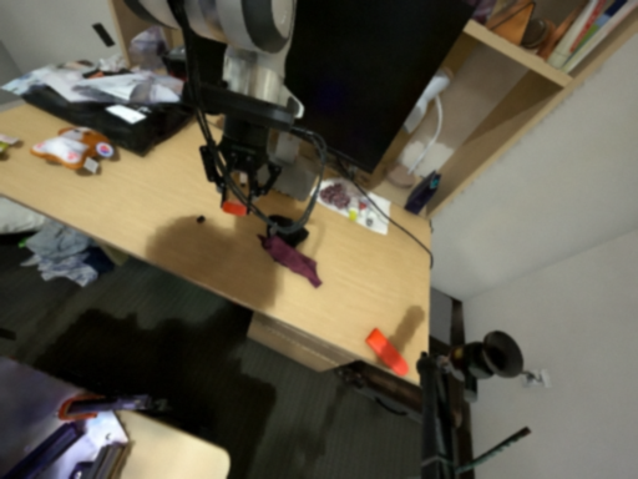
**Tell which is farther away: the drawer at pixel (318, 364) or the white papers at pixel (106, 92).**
The drawer.

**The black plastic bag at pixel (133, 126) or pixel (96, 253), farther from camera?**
Pixel (96, 253).

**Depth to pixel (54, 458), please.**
304 mm.

